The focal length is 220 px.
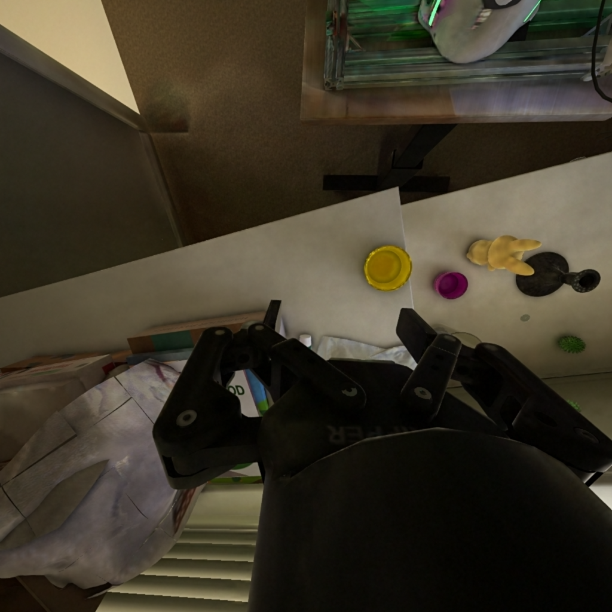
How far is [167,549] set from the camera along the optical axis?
1.035ft

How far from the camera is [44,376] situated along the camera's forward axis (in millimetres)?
337

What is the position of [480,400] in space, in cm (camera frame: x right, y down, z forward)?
(8.7, 4.7, 11.2)

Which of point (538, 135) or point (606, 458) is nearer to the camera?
point (606, 458)

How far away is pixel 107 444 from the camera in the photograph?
0.838 ft

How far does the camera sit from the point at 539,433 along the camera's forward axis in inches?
2.86

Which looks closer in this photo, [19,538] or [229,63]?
[19,538]

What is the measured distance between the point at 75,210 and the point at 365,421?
4.299 feet

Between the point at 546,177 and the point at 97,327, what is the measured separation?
911 millimetres

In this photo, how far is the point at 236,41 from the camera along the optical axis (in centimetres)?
116.3

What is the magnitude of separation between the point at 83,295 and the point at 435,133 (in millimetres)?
834

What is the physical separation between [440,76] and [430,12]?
90mm

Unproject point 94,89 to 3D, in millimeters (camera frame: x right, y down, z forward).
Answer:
(-984, -1009, 1046)

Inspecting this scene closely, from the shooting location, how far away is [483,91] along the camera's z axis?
440 mm

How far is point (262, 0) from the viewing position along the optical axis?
1104 millimetres

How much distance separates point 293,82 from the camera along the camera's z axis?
3.851 ft

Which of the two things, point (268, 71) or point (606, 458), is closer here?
point (606, 458)
